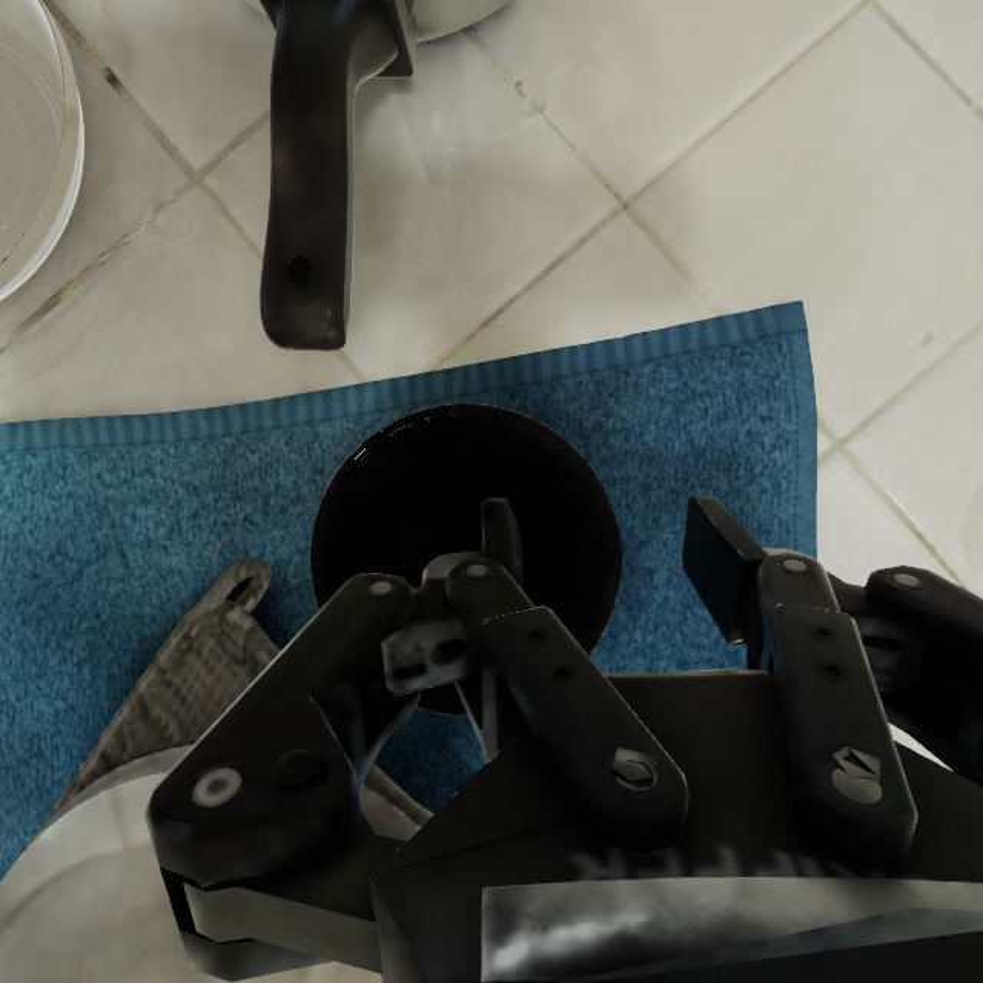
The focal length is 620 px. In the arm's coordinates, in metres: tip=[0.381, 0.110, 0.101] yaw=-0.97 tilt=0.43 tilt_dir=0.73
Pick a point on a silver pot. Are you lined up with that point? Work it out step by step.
Silver pot: at (321, 97)
Going straight down, the gripper lands at: (593, 525)
Gap right in the image ≈ -0.072 m
Gap up in the image ≈ 0.115 m
Image right, in the arm's axes = (cos(yaw), sin(yaw)) = (cos(-0.97), sin(-0.97)) = (0.565, -0.825)
Image up, in the arm's axes = (-sin(yaw), cos(yaw)) = (0.825, 0.565)
Move = gap right × image right + gap up × image up = -0.072 × (0.565, -0.825) + 0.115 × (0.825, 0.565) = (0.054, 0.124) m
Goal = tip + move = (0.381, 0.110) + (0.054, 0.124) = (0.435, 0.234) m
Distance to move = √(0.054² + 0.124²) = 0.135 m
Lined up (within 0.02 m)? 0.135 ≥ 0.02, so no
